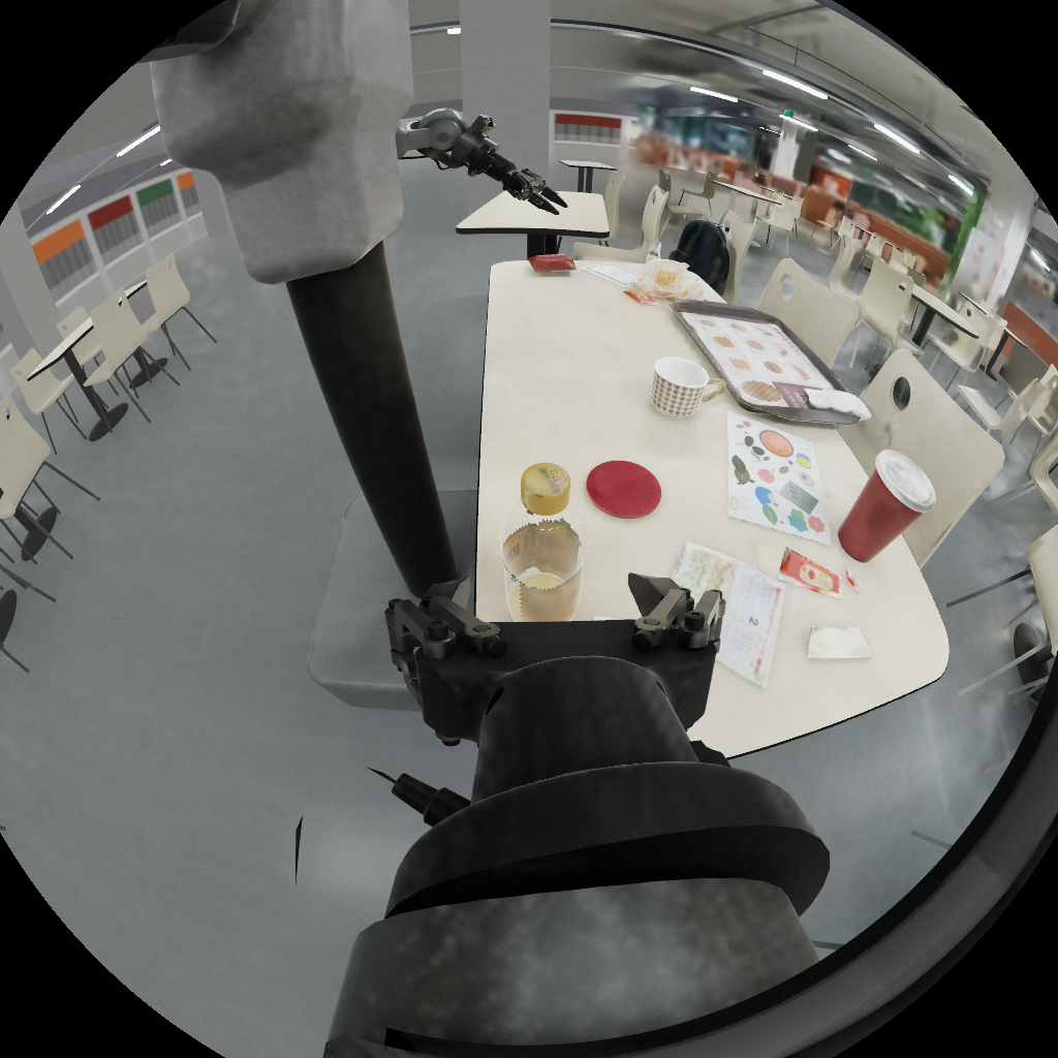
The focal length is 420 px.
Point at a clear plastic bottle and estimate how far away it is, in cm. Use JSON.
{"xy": [561, 542], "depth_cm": 25.9}
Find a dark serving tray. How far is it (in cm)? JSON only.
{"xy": [703, 307], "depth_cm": 79.7}
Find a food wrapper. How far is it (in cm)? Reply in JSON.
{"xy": [677, 269], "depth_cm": 84.7}
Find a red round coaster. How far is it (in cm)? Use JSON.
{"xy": [631, 494], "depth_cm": 46.8}
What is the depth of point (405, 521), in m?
0.711
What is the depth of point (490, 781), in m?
0.064
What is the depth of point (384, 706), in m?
0.925
